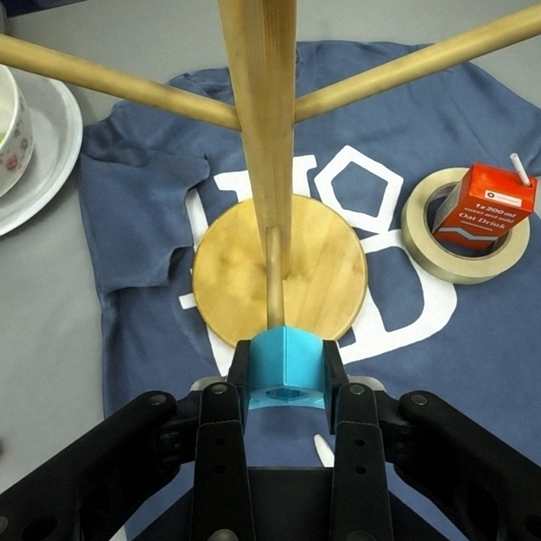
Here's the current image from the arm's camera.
| farther object (the light blue clothespin @ (301, 359) | the red drink carton @ (489, 215)) | The red drink carton |
| farther object (the point at (110, 527) | the wooden stand @ (249, 282)) | The wooden stand @ (249, 282) |
| farther object (the point at (425, 335) | the point at (211, 445)) | The point at (425, 335) |
| farther object (the point at (87, 231) | the point at (21, 532)) | The point at (87, 231) |
| farther object (the point at (46, 540) | the point at (44, 63)) | The point at (44, 63) |
